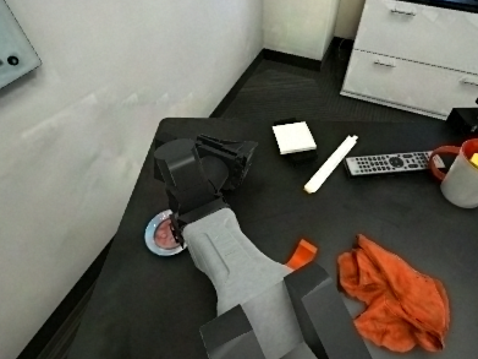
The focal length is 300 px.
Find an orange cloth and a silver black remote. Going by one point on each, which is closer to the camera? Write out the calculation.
Orange cloth: pixel (424, 304), depth ≈ 42.1 cm
Silver black remote: pixel (407, 163), depth ≈ 62.4 cm
Compare the depths: 42.1 < 62.4
Closer: orange cloth
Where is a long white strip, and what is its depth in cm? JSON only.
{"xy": [336, 158], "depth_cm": 65.2}
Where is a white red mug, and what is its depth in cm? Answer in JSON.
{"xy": [465, 194], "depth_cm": 54.8}
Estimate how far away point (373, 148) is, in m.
0.68
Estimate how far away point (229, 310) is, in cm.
19.8
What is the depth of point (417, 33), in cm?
169.0
